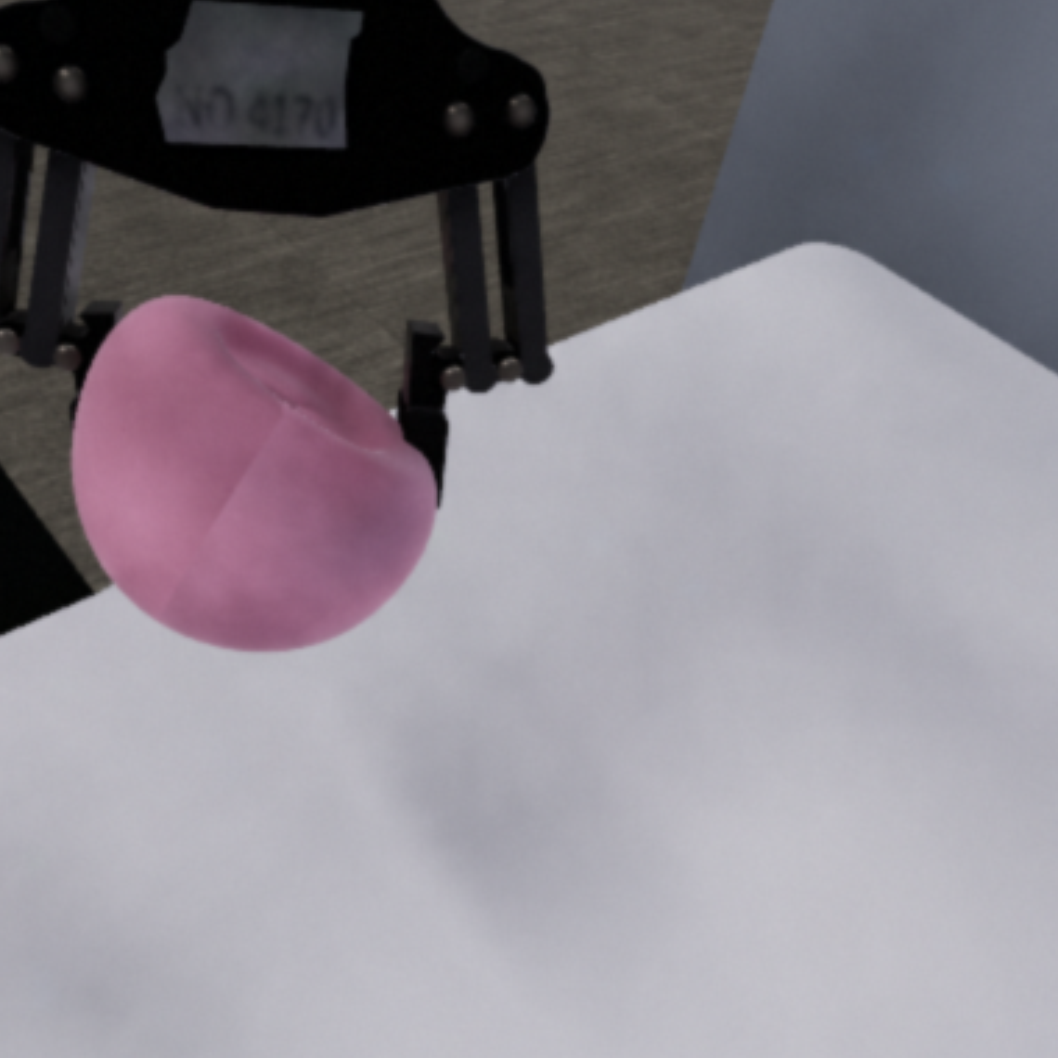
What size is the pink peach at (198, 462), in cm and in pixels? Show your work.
Real size: about 6.0 cm
Opposite edges: (84, 386), (395, 594)
Size in the image = sqrt((395 - 84)^2 + (594 - 386)^2) = 374 px
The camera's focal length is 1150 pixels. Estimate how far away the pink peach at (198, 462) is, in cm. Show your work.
Distance = focal length * real size / size in the image = 1150 * 6.0 / 374 = 18.4 cm
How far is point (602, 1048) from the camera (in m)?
0.29
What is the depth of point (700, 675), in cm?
37.9
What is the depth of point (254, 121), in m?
0.18
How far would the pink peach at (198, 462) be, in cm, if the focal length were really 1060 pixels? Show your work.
Distance = focal length * real size / size in the image = 1060 * 6.0 / 374 = 17.0 cm
